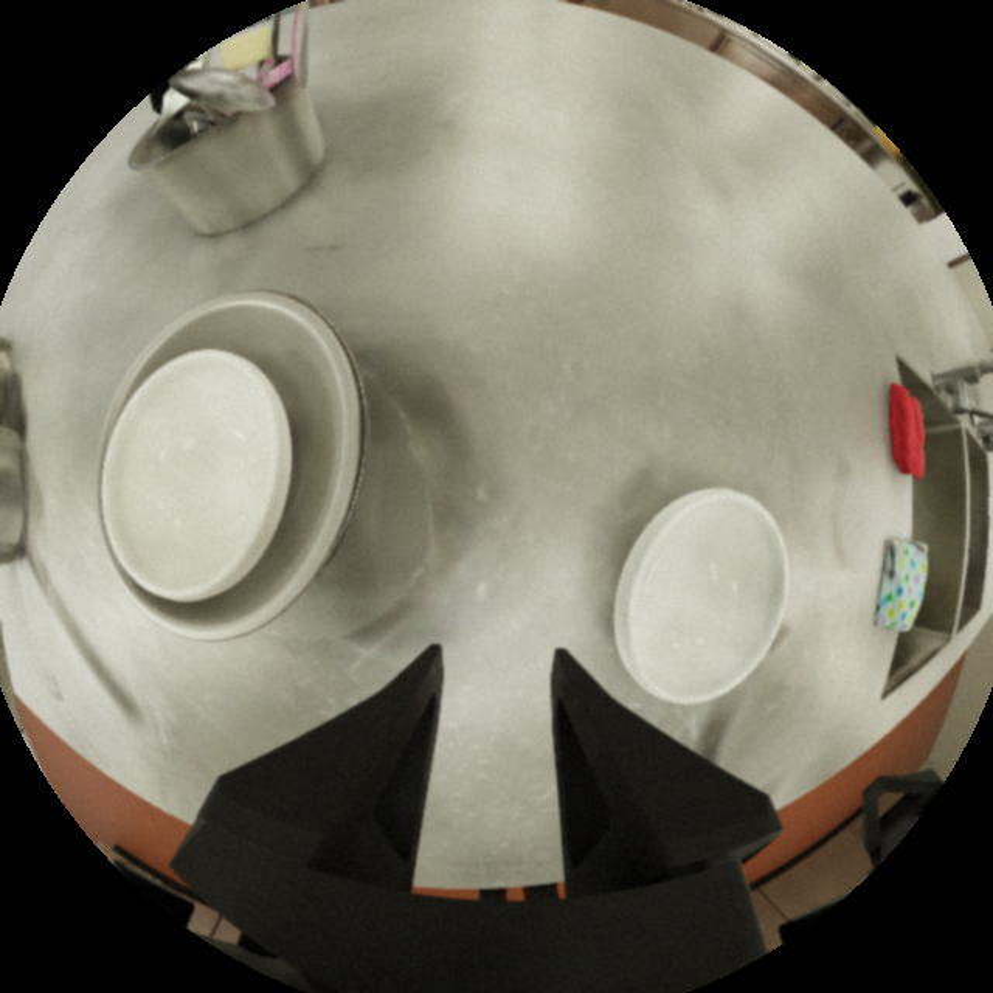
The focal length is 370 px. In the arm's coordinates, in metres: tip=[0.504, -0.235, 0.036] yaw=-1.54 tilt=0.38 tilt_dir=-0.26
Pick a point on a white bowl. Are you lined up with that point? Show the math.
White bowl: at (692, 608)
Where the gripper would land: (479, 590)
Gap right in the image: about 0.139 m
Gap up in the image: about -0.015 m
Image right, in the arm's axes = (cos(yaw), sin(yaw)) = (cos(-1.54), sin(-1.54)) = (0.031, -1.000)
Image up, in the arm's axes = (-sin(yaw), cos(yaw)) = (1.000, 0.031)
Move = gap right * image right + gap up * image up = 0.139 * (0.031, -1.000) + (-0.015) * (1.000, 0.031) = (-0.011, -0.139) m
Target = tip + move = (0.504, -0.235) + (-0.011, -0.139) = (0.493, -0.374) m
Length of the move = sqrt((-0.011)^2 + (-0.139)^2) = 0.139 m
Lined up (within 0.02 m)? 0.139 >= 0.02, so no
